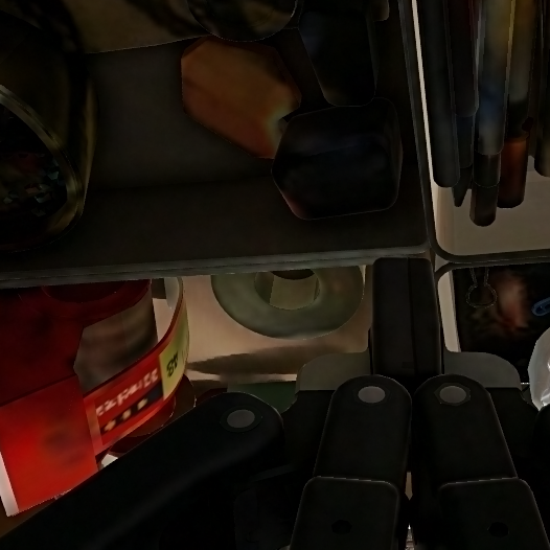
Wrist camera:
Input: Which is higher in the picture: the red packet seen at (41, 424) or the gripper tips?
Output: In the picture, the gripper tips appear higher than the red packet seen at (41, 424).
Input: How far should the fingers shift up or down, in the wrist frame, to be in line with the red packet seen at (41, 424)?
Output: A correction of 113 mm down.
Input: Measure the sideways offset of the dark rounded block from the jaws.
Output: Estimate: 21 mm to the left.
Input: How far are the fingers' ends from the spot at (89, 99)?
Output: Close to 191 mm.
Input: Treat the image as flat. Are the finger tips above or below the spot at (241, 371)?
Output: The finger tips appear above the spot at (241, 371) in the image.
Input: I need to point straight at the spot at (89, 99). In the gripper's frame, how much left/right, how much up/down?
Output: You'd move 103 mm to the left and 26 mm down.
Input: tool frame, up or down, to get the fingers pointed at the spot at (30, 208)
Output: In the gripper frame, the vertical direction toward the spot at (30, 208) is down.
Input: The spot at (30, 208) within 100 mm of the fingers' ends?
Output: No
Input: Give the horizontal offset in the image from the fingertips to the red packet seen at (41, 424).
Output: 116 mm to the left or so.
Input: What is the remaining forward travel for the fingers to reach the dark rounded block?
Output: About 138 mm along the axis.
